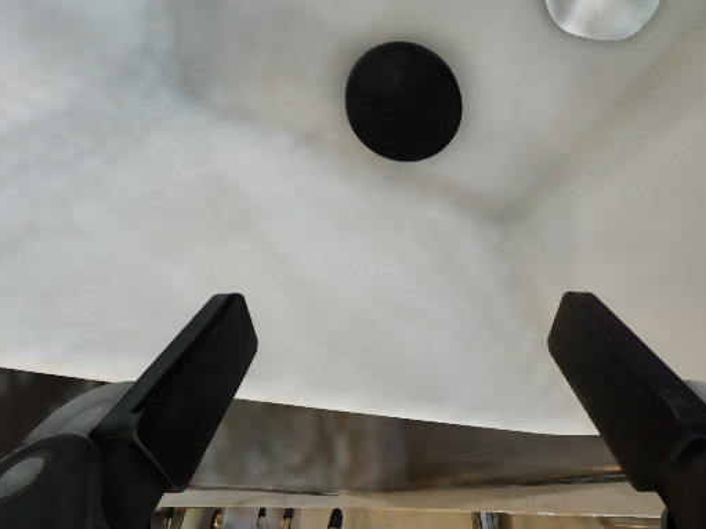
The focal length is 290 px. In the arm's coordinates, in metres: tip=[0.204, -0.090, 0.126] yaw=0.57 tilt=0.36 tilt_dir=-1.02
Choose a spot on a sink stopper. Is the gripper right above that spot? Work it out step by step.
Sink stopper: pixel (413, 84)
Where the gripper would land: (399, 114)
Offset right in the picture ≈ 0.008 m
Offset up in the picture ≈ 0.016 m
Picture right, in the arm's axes = (cos(yaw), sin(yaw)) = (cos(0.57), sin(0.57)) = (0.842, 0.540)
Picture up, in the arm's axes = (-sin(yaw), cos(yaw)) = (-0.540, 0.842)
Move = offset right × picture right + offset up × picture up = 0.008 × (0.842, 0.540) + 0.016 × (-0.540, 0.842) = (-0.002, 0.018) m
Goal = tip + move = (0.204, -0.090) + (-0.002, 0.018) = (0.202, -0.072) m
Distance to move = √((-0.002)² + 0.018²) = 0.018 m
Lined up (within 0.02 m)? 0.018 < 0.02, so yes
